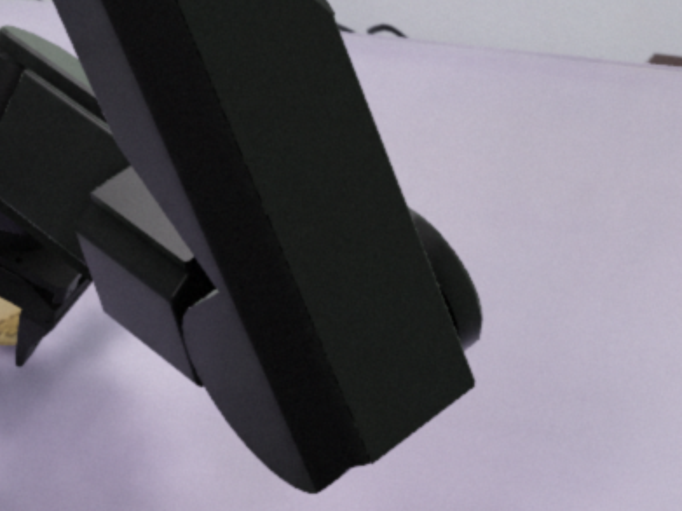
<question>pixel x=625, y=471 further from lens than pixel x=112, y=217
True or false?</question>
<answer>true</answer>
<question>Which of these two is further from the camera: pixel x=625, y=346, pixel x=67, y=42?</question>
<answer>Pixel x=67, y=42.</answer>
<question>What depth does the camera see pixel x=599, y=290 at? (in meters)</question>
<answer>Its depth is about 1.62 m.</answer>
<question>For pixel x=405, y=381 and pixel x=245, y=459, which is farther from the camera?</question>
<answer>Pixel x=245, y=459 is deeper.</answer>
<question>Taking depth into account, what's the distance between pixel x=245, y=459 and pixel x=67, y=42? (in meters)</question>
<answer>Roughly 0.50 m in a straight line.</answer>
